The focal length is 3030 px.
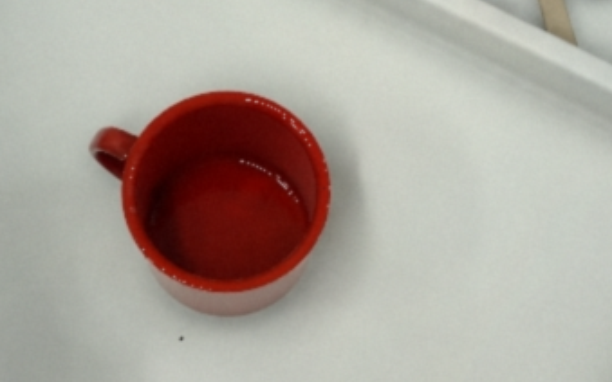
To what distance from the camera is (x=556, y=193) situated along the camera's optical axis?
1.418 meters

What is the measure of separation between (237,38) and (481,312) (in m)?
0.174

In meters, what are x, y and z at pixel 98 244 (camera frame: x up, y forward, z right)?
(-0.025, 1.410, -0.096)

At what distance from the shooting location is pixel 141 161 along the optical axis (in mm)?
1338

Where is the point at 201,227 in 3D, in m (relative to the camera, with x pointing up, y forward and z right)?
(-0.017, 1.409, -0.049)

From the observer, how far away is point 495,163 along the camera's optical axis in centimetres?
142.2

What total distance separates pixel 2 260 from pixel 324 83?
172mm

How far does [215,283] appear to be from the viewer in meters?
1.321

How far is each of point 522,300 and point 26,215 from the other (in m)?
0.234

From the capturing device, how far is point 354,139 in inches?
56.05

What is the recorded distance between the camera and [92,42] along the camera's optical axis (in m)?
1.434

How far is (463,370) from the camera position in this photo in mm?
1397

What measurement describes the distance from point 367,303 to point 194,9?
0.539ft

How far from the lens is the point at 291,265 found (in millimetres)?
1324
